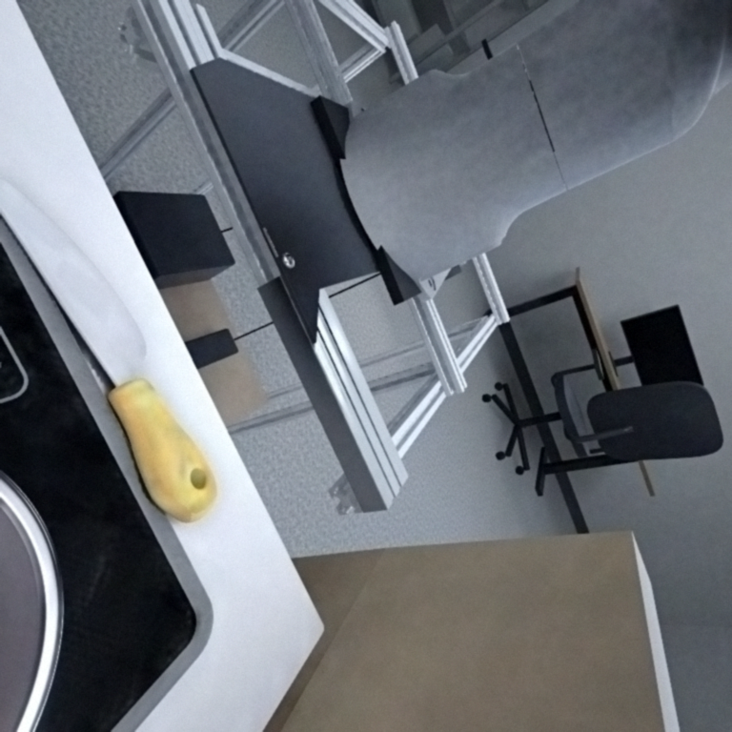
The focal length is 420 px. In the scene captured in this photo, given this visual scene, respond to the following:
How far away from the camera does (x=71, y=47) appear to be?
3.165 ft

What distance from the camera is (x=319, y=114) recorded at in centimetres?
33.0

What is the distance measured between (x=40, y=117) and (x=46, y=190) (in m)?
0.031

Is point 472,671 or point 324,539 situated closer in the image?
point 472,671

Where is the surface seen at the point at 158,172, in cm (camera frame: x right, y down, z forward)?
(-52.4, -48.8, 107.1)

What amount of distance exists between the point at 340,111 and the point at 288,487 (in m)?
0.966

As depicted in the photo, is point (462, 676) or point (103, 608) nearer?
point (103, 608)

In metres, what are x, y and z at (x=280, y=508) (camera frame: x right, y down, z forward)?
(-0.220, 0.367, 1.090)

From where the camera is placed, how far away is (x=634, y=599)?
0.162 metres

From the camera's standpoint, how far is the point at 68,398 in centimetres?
13.8

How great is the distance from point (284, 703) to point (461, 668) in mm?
80

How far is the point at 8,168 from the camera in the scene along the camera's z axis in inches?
5.77

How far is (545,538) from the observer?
8.41 inches

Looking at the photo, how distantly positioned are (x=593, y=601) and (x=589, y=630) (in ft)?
0.045

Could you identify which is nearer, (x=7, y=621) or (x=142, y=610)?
(x=7, y=621)

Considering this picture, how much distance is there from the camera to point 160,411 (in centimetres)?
15.5

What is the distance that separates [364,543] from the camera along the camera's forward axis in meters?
1.329

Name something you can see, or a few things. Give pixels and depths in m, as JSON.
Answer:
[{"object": "toy knife", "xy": [178, 464], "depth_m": 0.151}]
